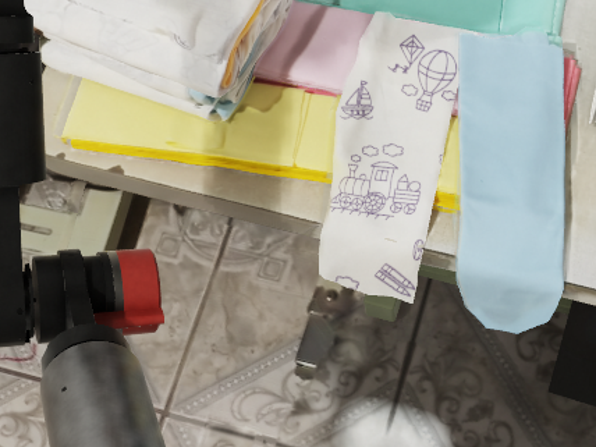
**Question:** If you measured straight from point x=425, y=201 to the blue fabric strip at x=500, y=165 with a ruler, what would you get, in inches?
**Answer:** 3.0 inches

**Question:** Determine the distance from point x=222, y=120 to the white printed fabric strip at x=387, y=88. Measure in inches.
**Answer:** 6.1 inches

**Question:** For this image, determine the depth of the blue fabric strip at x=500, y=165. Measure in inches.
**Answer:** 44.2 inches

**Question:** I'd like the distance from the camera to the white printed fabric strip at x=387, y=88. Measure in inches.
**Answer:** 45.7 inches

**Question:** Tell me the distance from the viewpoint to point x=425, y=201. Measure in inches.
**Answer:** 44.2 inches

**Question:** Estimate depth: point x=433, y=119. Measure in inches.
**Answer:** 45.1 inches

